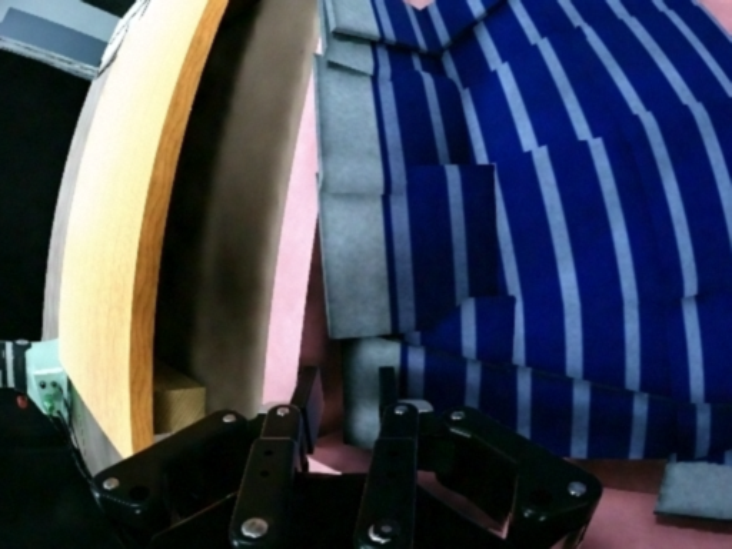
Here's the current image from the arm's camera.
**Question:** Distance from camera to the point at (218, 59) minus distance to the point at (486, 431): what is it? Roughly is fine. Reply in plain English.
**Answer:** Relative to the camera, the point at (218, 59) is deeper than the point at (486, 431) by 11 in.

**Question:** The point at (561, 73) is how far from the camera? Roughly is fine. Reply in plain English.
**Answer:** From the lens, the point at (561, 73) is about 5 in away.

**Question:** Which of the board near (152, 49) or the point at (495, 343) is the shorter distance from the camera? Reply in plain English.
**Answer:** Between the board near (152, 49) and the point at (495, 343), the one closer to the camera is the point at (495, 343).

